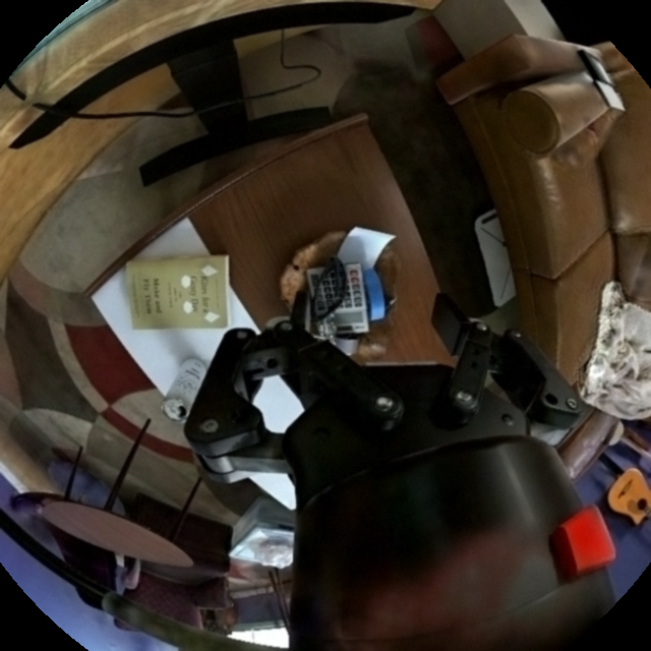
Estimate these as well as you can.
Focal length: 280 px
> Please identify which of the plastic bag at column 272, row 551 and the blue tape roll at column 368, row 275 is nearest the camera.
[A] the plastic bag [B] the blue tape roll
[B] the blue tape roll
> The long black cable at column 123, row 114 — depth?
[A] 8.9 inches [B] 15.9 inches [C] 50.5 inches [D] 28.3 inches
[A] 8.9 inches
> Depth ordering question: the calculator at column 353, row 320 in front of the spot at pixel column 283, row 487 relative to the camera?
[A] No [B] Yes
[B] Yes
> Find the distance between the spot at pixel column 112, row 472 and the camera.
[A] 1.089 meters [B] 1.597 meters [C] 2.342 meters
[A] 1.089 meters
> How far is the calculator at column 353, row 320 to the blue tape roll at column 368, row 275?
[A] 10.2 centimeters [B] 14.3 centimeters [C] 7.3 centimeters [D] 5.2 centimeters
[A] 10.2 centimeters
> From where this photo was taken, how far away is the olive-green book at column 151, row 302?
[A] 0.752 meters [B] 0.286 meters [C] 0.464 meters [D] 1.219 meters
[C] 0.464 meters
